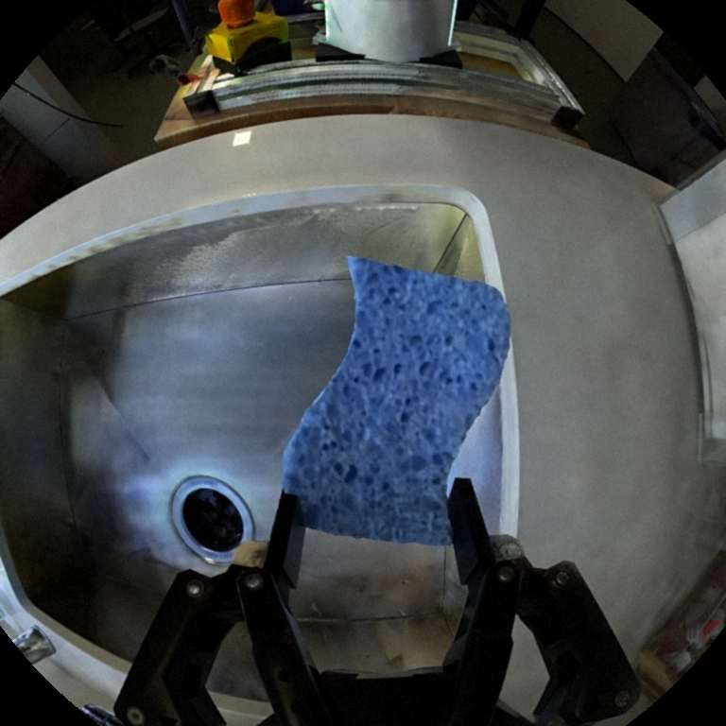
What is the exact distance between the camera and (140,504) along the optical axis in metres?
0.311

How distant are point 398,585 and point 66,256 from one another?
499 mm

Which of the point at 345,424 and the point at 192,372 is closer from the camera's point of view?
the point at 345,424

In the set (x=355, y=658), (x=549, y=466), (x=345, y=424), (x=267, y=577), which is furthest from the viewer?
(x=355, y=658)

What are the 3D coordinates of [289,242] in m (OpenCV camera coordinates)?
(-0.064, -0.104, 0.249)

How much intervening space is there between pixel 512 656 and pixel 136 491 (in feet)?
1.500

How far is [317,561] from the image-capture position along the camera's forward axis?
308 mm

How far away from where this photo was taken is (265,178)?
178mm

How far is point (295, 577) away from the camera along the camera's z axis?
0.088 meters

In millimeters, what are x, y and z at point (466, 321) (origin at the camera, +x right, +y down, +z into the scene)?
(39, -16, 111)

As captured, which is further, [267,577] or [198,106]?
[198,106]

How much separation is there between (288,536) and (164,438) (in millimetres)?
328

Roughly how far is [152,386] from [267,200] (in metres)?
0.286

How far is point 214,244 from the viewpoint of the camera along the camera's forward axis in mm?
233

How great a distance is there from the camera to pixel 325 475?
0.105 meters

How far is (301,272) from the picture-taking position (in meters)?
0.315

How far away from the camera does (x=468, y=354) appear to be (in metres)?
0.111
